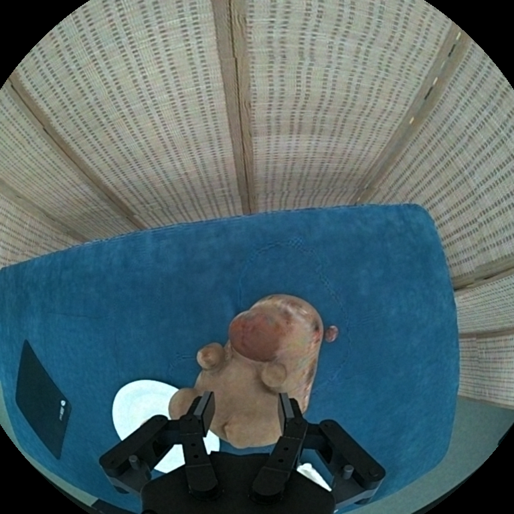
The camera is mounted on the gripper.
(1) Alignment to the spot at (296, 359), two components please: lateral and vertical.
(1) 5.2cm right and 1.2cm up
(2) 5.2cm left and 1.2cm up
Solution: (1)
(2) How big is the gap between the gripper tips and the spot at (201, 373)?
(1) 11.6cm
(2) 18.6cm
Solution: (1)
(3) fingertips—the spot at (156, 395) distance?
(1) 25.1cm
(2) 12.8cm
Solution: (1)
(4) Along the approach direction, how far is the spot at (296, 359) past the fingertips?
(1) 6.7cm
(2) 13.1cm
Solution: (1)
